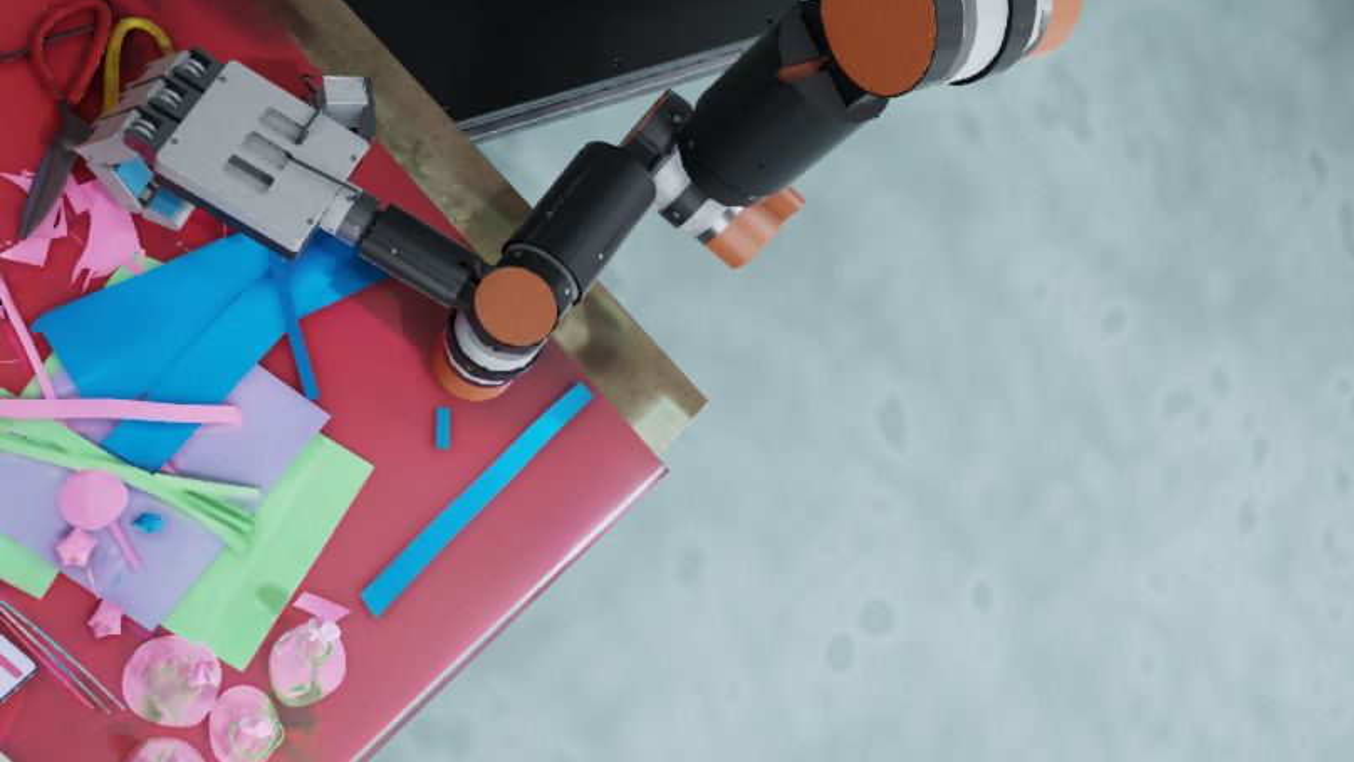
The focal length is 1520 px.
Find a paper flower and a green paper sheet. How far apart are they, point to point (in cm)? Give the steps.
Paper flower: at (244, 710), depth ~ 115.8 cm
Green paper sheet: at (260, 589), depth ~ 118.0 cm
Difference in the image plane ~ 8.9 cm
Depth difference = 118.0 - 115.8 = 2.2 cm
Distance = sqrt(difference in the image plane**2 + depth difference**2) = sqrt(8.9**2 + 2.2**2) = 9.2 cm
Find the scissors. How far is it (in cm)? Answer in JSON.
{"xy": [57, 161], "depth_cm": 116.0}
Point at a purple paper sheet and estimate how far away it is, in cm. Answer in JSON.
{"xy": [160, 578], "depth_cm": 114.6}
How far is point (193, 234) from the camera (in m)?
1.207
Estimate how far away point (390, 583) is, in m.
1.222
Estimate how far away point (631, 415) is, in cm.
135.5
